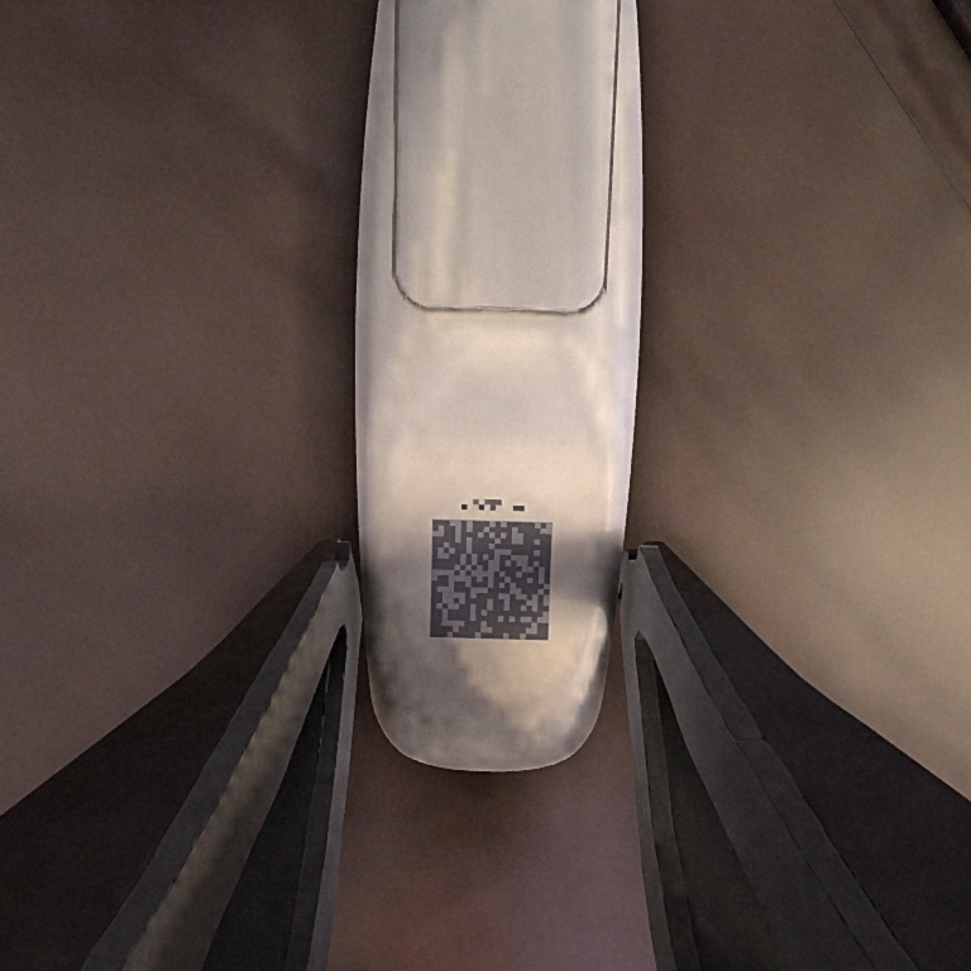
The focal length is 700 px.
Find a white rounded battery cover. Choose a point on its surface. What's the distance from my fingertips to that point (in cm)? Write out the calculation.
Where the fingertips would meet: pixel (490, 567), depth: about 10.6 cm
White rounded battery cover: pixel (522, 110), depth: about 8.4 cm
Forward = object depth - fingertip depth = 8.4 - 10.6 = -2.2 cm
Right of the fingertips: about 0.4 cm
Down from the fingertips: about -5.7 cm
Total distance = sqrt(forward^2 + right^2 + down^2) = sqrt((-2.2)^2 + 0.4^2 + (-5.7)^2) = 6.1 cm
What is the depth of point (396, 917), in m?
0.126
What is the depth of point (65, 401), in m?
0.111
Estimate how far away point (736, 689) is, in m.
0.067
